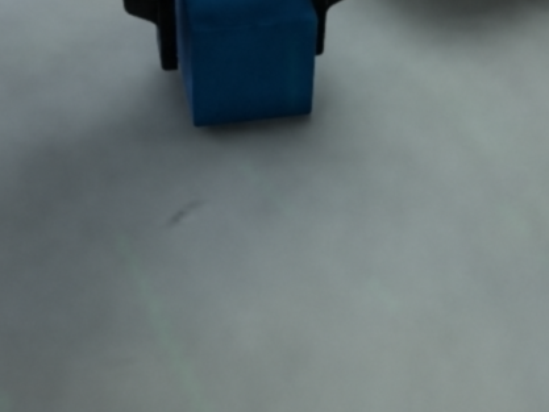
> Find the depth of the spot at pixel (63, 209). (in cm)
43.0 centimetres
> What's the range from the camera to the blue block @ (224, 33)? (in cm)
42.9 centimetres
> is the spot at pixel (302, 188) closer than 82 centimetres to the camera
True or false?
true
